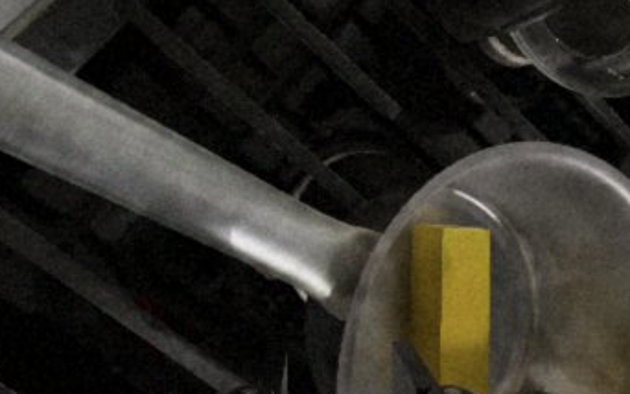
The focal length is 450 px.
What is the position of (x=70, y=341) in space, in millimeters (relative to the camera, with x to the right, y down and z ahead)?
(-117, 68, 221)

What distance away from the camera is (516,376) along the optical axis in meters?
0.246

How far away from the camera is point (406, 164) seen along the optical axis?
0.903ft

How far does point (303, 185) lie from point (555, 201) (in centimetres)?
13.0

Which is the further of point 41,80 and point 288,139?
point 288,139

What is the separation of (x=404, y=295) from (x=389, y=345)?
24 mm

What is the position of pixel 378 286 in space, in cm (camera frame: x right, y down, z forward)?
(3.1, 4.2, 22.2)

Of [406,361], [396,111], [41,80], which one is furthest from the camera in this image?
[396,111]

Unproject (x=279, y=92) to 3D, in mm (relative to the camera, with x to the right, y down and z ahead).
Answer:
(-23, -67, 278)

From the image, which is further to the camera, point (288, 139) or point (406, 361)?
point (288, 139)

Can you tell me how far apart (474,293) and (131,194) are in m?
0.160

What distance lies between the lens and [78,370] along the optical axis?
223 millimetres

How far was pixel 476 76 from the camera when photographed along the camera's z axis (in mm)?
250

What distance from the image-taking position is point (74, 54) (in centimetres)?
18.6

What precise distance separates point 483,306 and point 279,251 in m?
0.124

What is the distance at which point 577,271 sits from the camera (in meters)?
0.222

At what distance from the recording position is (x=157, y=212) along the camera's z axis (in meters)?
0.111

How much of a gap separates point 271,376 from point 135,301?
133mm

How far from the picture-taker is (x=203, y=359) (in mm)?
203

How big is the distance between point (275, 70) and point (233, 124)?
41mm

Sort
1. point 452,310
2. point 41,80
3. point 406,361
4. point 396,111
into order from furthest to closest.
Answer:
point 396,111 > point 452,310 > point 406,361 > point 41,80

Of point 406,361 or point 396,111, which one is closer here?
point 406,361

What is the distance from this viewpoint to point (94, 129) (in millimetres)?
100
